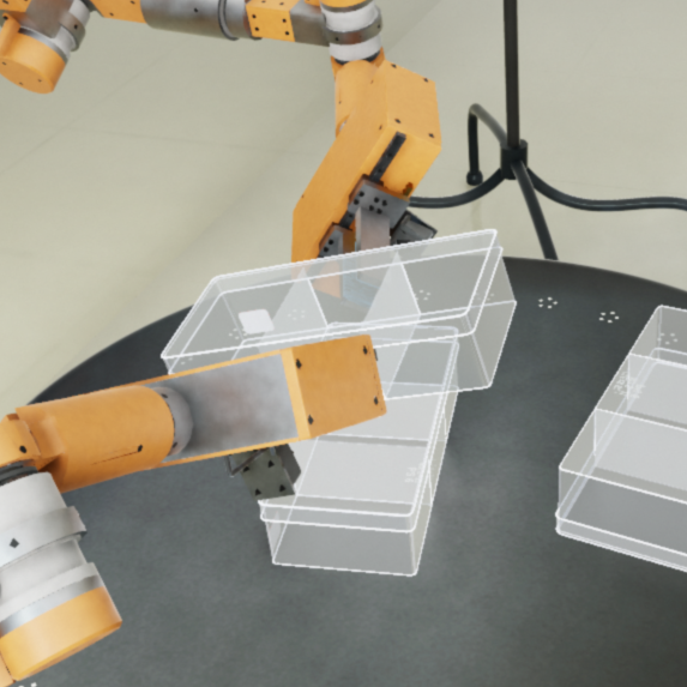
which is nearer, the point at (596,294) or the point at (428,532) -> The point at (428,532).
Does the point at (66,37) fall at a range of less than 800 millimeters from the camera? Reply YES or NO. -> NO.
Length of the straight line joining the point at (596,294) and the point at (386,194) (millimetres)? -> Straight line: 261 millimeters.
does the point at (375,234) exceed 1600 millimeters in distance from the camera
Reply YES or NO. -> NO.
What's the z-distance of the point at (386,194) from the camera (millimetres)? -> Roughly 877 millimeters from the viewpoint.
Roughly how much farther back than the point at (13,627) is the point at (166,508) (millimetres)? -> Something like 410 millimeters.
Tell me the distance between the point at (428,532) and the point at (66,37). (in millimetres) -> Roughly 605 millimeters.
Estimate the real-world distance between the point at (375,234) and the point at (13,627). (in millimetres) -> approx 467 millimeters
